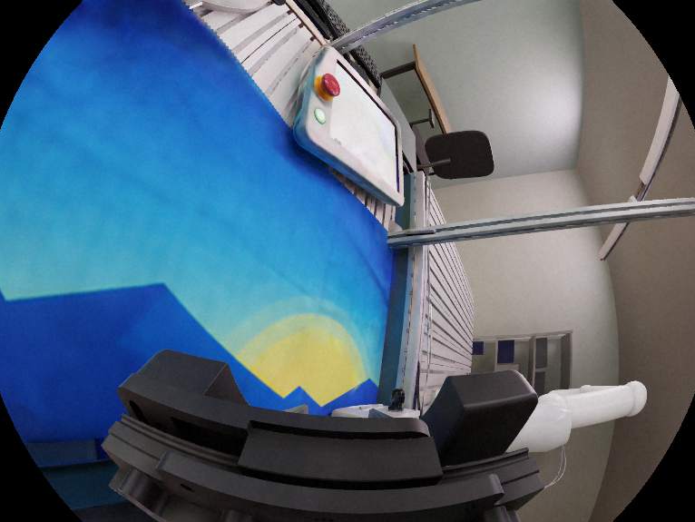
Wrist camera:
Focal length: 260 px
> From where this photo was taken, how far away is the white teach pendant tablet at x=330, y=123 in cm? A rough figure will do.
About 34 centimeters.
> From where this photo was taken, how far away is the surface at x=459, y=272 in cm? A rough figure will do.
About 102 centimeters.
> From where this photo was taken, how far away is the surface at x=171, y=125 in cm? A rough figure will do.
About 18 centimeters.
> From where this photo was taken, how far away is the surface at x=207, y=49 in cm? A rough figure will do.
About 19 centimeters.
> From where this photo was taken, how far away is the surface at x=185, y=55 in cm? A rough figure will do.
About 17 centimeters.
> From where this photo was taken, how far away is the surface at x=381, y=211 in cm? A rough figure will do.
About 56 centimeters.
